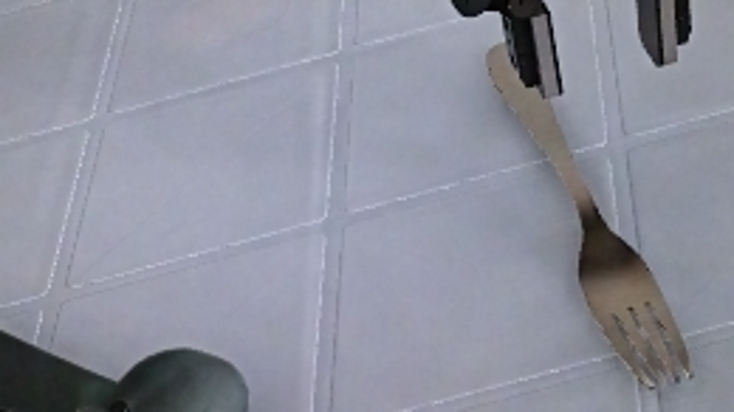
So how far is point <289, 215> from the metal fork at <605, 258>? (in cm) Roughly is fine.
13

Are the camera and point <289, 215> separated by more than 100 cm? Write 1 for yes and 0 for no.
0

Using depth, how far is point <43, 207> from point <151, 63>? (in cm) Roughly is fine.
10

Measure the straight-line distance from point <320, 280> to point <114, 35>. (in cm) Roughly is fine.
22

How far back from the lens is the metal fork at <605, 258>? (in cm) Roughly is fine.
62

